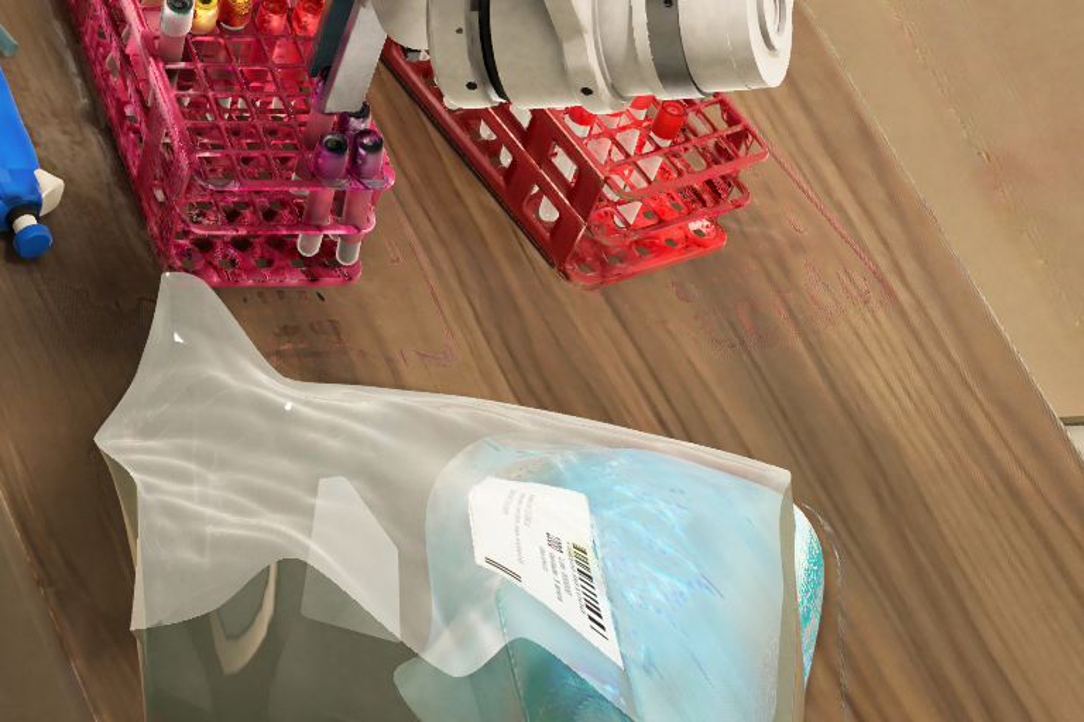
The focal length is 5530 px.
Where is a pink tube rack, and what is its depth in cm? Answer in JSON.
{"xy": [177, 212], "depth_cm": 270.5}
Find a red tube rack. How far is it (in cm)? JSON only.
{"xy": [589, 182], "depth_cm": 277.7}
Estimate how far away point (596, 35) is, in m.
2.254
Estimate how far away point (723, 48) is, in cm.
224.1
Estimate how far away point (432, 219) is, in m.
2.812
